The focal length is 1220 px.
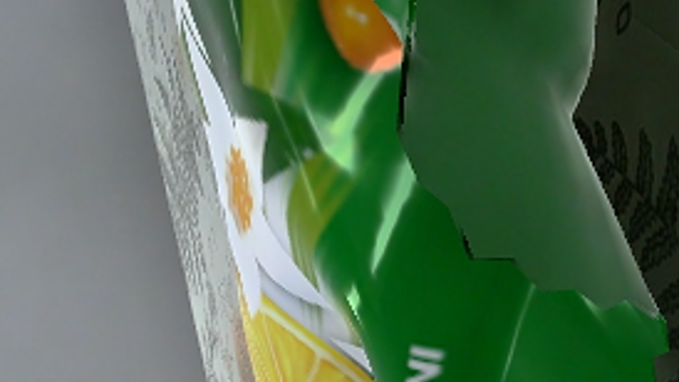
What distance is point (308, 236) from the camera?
0.087 m

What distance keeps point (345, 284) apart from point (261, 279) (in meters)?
0.019

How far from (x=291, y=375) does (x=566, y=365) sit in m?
0.037

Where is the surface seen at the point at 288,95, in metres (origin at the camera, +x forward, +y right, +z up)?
(0.083, -0.003, 0.006)

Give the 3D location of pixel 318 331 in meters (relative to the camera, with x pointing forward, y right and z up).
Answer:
(0.101, -0.002, -0.012)

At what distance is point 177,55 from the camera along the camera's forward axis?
0.465 m

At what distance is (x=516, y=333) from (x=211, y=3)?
0.102 ft

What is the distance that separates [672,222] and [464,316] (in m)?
0.061

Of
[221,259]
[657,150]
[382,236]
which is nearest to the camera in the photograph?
[382,236]

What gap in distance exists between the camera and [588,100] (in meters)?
0.150

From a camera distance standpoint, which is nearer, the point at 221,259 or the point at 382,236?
the point at 382,236

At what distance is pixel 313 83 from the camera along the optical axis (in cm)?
8.2

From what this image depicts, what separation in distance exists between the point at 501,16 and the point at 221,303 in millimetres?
412

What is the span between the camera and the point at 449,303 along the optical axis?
0.268 ft

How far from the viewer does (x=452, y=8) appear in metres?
0.062

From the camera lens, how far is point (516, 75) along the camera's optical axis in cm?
6.4

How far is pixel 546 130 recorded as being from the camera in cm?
6.4

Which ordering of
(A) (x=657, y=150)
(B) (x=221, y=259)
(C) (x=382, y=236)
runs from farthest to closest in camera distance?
(B) (x=221, y=259) > (A) (x=657, y=150) > (C) (x=382, y=236)

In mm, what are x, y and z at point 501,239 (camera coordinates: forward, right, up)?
(59, 8, -2)

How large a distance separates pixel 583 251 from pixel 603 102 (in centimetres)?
8.7

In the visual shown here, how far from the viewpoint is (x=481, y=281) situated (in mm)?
80

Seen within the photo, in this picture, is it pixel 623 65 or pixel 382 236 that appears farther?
pixel 623 65
